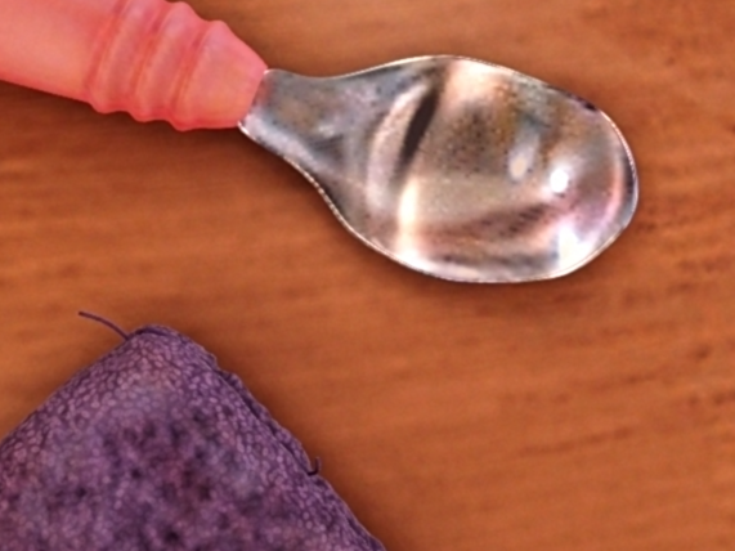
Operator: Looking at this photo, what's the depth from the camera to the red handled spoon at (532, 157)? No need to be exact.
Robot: 12 cm
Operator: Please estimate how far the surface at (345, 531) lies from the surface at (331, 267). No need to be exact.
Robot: 4 cm
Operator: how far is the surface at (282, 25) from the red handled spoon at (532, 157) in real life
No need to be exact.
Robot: 4 cm
